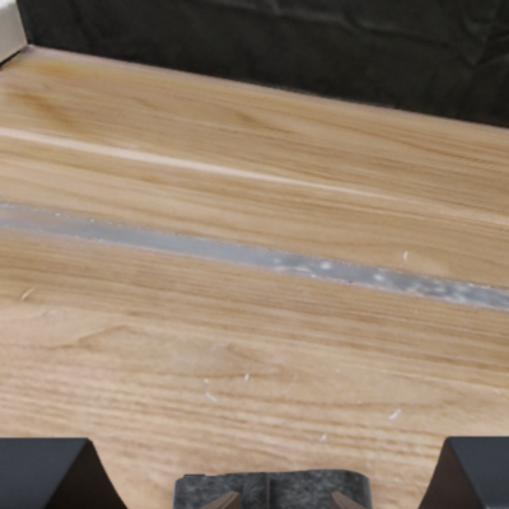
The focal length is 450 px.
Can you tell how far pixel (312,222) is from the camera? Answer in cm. approximately 34.8 cm
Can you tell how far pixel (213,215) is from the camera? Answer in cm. approximately 34.0 cm
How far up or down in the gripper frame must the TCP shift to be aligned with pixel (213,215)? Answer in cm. up 3.2 cm
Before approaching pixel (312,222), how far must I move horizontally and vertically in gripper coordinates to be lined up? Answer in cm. right 1.9 cm, up 2.6 cm
